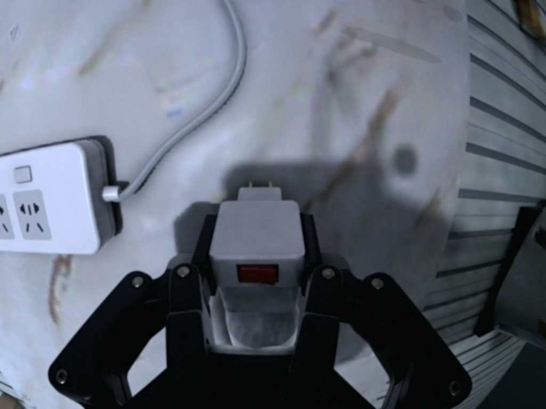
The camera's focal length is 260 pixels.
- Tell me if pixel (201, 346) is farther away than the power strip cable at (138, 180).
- No.
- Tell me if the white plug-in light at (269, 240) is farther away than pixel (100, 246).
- No.
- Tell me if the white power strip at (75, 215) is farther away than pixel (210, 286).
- Yes.
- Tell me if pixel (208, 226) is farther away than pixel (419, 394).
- Yes.
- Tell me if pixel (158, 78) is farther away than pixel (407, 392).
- Yes.
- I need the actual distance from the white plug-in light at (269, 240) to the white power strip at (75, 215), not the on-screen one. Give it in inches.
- 4.8 inches.
